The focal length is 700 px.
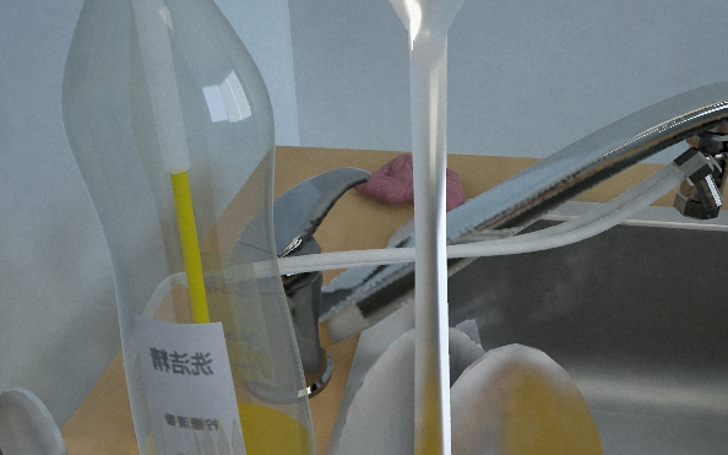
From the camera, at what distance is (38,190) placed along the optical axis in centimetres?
43.9

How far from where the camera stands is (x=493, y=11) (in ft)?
2.990

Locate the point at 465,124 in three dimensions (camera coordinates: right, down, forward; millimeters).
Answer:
(145, -148, 996)

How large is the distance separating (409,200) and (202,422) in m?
0.334

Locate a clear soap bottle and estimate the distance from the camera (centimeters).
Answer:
[177,183], 21.2 centimeters

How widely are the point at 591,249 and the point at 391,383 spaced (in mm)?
477

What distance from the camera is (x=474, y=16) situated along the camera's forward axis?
0.919 metres

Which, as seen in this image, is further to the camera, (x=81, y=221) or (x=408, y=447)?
(x=81, y=221)

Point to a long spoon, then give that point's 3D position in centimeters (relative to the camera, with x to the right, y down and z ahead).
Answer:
[432,10], at (0.8, -2.5, 8.0)

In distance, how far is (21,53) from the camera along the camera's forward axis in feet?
1.362

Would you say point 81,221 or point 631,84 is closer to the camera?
point 81,221

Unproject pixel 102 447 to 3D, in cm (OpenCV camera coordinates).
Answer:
(-13.2, 11.1, 35.1)

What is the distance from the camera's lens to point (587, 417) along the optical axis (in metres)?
0.095

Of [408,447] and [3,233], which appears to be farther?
[3,233]

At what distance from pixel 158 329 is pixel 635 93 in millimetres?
843

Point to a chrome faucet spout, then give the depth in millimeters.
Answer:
(663, 125), 333 millimeters

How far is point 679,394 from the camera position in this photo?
0.574 meters

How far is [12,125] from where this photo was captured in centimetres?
41.1

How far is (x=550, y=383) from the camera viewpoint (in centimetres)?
9.6

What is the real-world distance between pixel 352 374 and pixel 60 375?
0.717 ft
